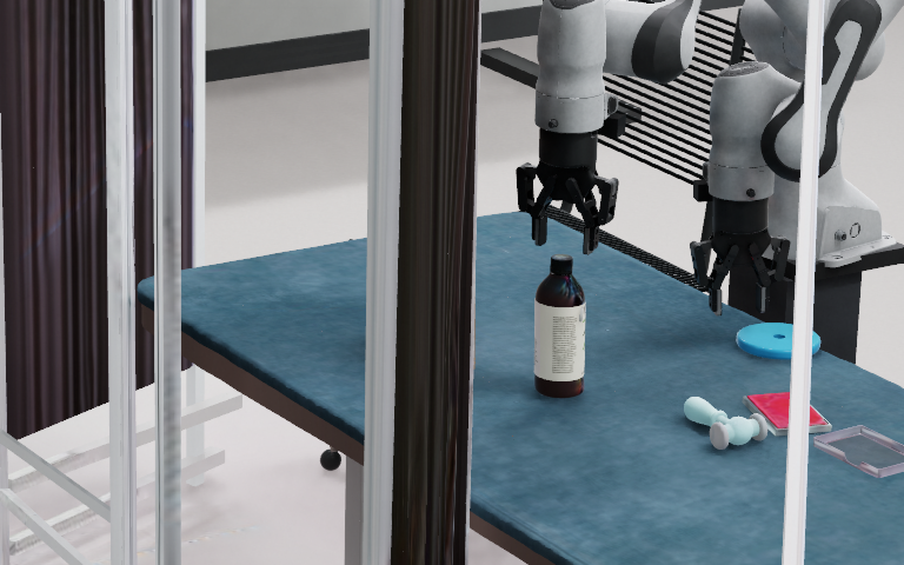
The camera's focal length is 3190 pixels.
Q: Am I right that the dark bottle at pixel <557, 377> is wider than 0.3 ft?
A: No
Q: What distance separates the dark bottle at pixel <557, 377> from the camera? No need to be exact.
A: 14 ft
